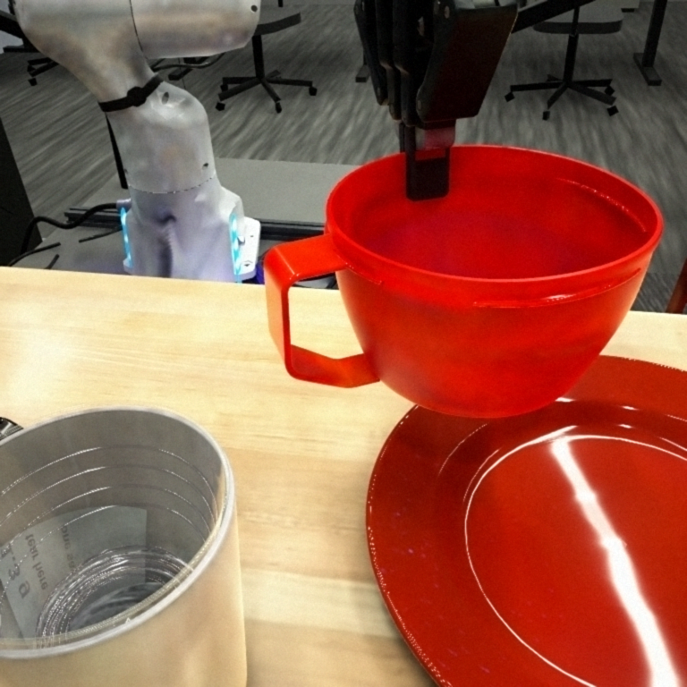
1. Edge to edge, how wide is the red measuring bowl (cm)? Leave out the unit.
13.1
